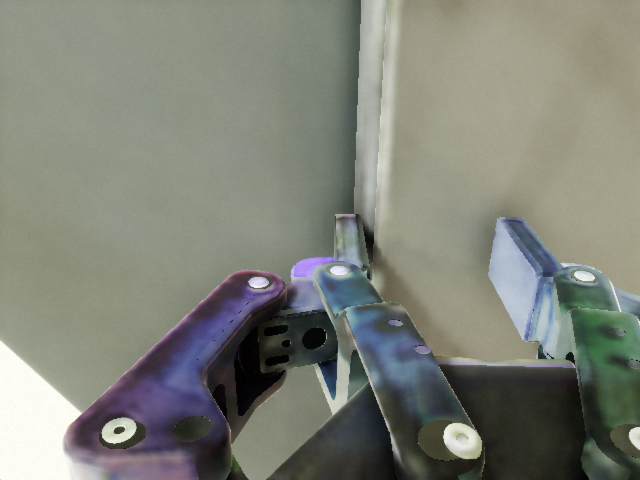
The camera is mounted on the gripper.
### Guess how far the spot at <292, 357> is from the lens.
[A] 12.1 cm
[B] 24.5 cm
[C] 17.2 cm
[A] 12.1 cm

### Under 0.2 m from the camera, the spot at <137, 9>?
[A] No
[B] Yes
[B] Yes

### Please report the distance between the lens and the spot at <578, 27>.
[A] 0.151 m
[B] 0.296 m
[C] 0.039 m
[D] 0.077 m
[A] 0.151 m

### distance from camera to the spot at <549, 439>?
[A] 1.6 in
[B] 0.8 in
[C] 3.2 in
[C] 3.2 in

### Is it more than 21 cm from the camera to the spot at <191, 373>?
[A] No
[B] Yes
[A] No

